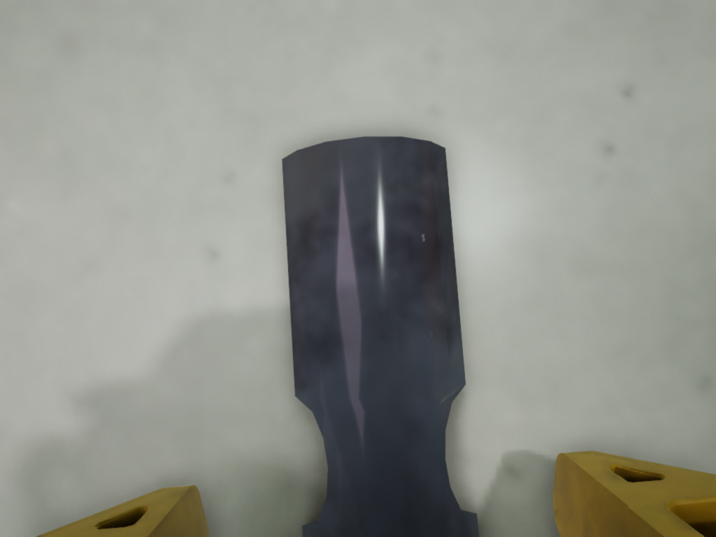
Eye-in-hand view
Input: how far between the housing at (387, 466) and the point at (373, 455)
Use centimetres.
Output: 0.3
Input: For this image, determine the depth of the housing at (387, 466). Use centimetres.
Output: 9.6
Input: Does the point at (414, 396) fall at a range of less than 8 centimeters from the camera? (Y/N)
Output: N
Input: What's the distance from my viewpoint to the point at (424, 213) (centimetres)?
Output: 10.4
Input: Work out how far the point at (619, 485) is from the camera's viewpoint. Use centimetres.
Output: 7.4
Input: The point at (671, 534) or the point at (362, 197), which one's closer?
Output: point at (671, 534)
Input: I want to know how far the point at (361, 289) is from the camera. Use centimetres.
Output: 10.0
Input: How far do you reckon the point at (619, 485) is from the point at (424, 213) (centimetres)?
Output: 5.4
